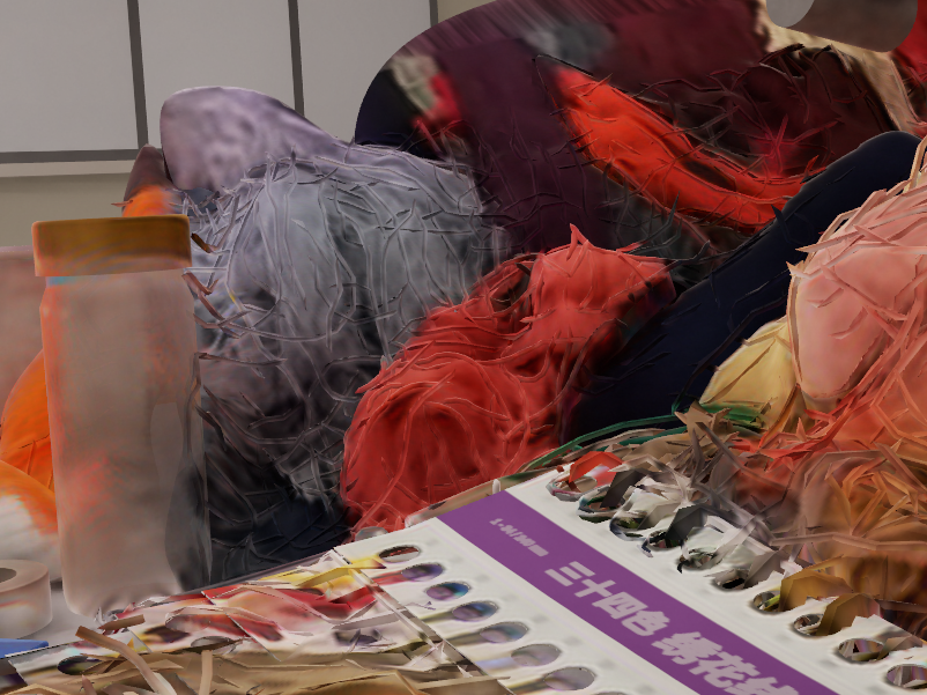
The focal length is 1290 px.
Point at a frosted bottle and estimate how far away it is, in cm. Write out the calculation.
Position in the image: (118, 382)
Edges: (50, 449), (203, 438)
Apparent size = √((203 − 50)² + (449 − 438)²) = 153 px
Real size ≈ 5.5 cm
Distance from the camera = focal length × real size / apparent size = 1290 × 5.5 / 153 = 46.4 cm
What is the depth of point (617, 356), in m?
0.547
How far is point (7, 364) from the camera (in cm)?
68.4
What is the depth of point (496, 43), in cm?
68.1
